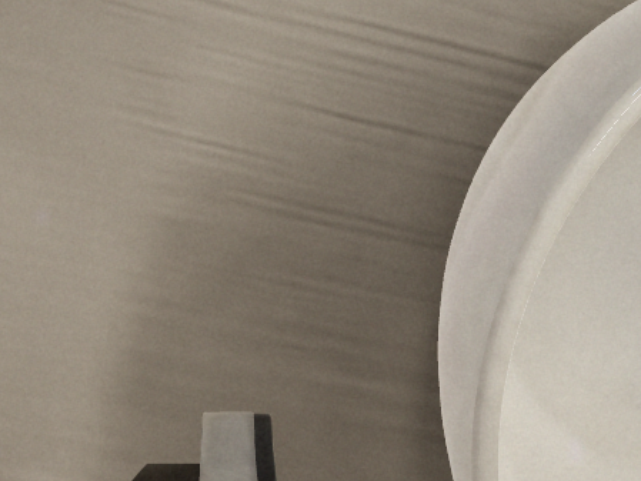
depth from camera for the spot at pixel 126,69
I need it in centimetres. 27.3 centimeters from the camera.
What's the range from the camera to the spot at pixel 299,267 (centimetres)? I'd estimate 29.1 centimeters.
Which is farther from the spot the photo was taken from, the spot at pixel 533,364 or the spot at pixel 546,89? That would be the spot at pixel 533,364.
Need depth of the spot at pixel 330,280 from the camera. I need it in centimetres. I'd say 29.4 centimeters.
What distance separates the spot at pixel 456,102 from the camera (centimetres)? The spot at pixel 456,102 sits about 29.0 centimeters away.
